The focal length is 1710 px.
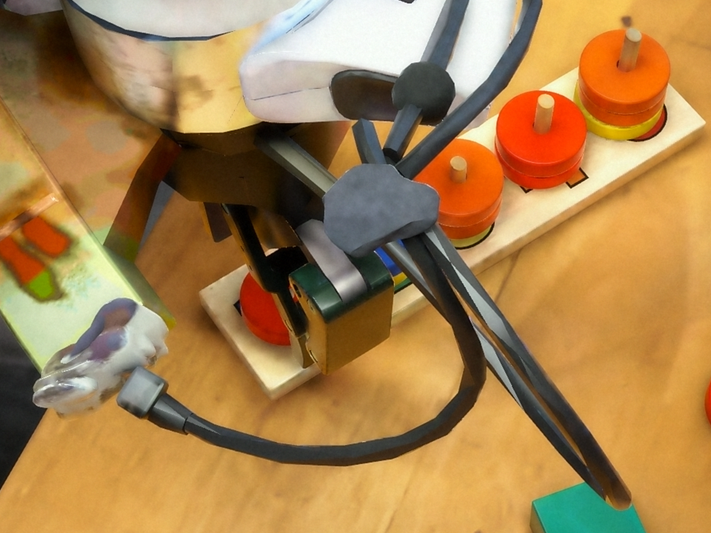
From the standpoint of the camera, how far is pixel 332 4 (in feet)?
1.510

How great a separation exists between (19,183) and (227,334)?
0.206m

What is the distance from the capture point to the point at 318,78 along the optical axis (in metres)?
0.463

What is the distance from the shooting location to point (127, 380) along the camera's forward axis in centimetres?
45.8

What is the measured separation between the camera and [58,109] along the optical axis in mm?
488

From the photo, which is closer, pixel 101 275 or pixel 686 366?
pixel 101 275

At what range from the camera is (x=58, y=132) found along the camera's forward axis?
483 millimetres

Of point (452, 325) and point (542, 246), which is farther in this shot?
point (542, 246)

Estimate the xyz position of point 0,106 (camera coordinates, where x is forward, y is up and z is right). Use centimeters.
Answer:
(48.6, 4.5, -10.1)

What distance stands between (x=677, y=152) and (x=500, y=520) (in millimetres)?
180

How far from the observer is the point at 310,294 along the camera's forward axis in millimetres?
541

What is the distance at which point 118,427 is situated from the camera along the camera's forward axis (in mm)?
665

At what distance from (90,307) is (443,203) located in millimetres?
238

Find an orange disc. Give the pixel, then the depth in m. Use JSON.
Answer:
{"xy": [656, 64], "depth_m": 0.685}

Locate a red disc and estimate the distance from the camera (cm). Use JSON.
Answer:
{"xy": [566, 140], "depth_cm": 68.0}

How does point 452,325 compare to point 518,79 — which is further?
point 518,79

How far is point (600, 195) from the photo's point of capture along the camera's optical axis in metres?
0.700

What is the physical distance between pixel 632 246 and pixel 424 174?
0.092m

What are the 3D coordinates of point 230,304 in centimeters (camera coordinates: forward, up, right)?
(67.5, -1.5, -4.9)
